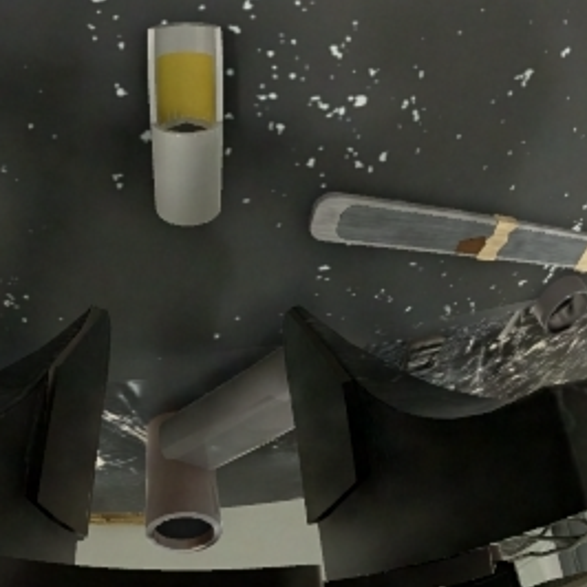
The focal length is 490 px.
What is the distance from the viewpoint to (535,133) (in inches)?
6.85

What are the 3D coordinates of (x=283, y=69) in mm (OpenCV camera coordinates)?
(-1, -68, 139)

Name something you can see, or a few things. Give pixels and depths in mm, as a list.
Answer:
- long flat gray bar [519, 246]: 208 mm
- short hollow cylinder [195, 188]: 138 mm
- gray pipe ring [563, 283]: 237 mm

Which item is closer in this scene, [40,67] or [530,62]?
[40,67]

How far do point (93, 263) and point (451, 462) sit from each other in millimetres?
155

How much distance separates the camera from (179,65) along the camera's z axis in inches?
5.04

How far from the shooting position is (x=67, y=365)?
0.093 m

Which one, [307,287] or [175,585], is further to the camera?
[307,287]

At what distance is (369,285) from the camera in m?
0.212

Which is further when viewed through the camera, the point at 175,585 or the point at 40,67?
the point at 40,67

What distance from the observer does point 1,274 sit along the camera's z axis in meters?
0.169

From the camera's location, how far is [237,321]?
0.211 m

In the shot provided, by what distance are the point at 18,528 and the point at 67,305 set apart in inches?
5.25

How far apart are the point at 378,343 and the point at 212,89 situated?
6.03 inches

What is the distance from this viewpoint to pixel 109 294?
0.615ft

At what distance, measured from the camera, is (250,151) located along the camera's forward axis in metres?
0.156

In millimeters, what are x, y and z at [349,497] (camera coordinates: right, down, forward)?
(14, 43, 98)

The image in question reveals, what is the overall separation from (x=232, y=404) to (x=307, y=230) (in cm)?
8.4
